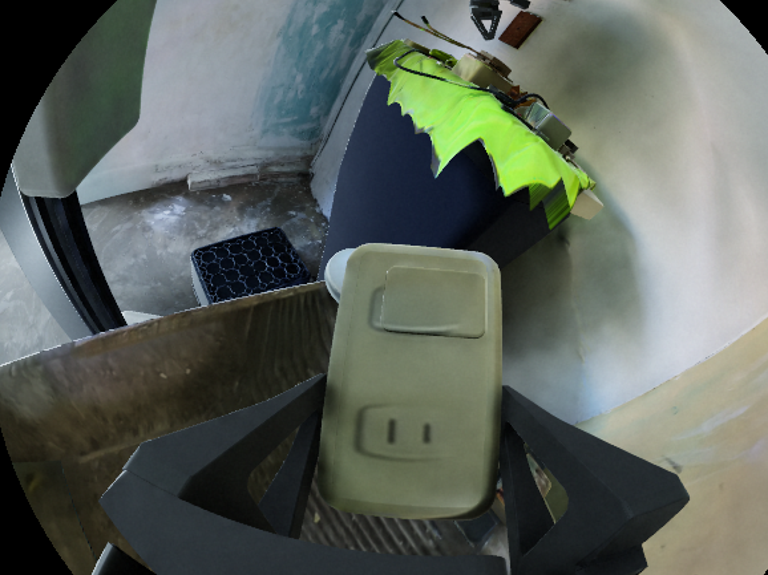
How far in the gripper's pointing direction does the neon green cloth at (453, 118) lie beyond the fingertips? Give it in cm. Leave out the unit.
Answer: 39.5
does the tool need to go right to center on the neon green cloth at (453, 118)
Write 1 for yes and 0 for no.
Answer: 1
